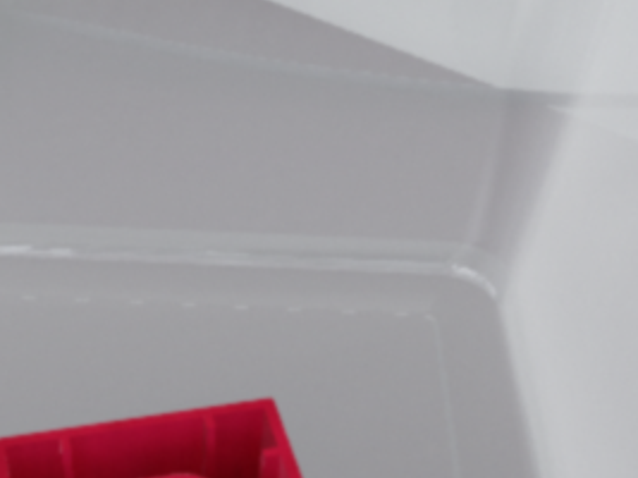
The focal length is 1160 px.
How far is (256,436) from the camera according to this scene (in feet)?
0.431

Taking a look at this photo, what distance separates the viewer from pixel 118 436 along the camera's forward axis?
0.125m

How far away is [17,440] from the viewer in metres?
0.121

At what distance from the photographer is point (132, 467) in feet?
0.422

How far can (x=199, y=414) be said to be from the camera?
127mm

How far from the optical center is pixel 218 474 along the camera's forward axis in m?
0.134
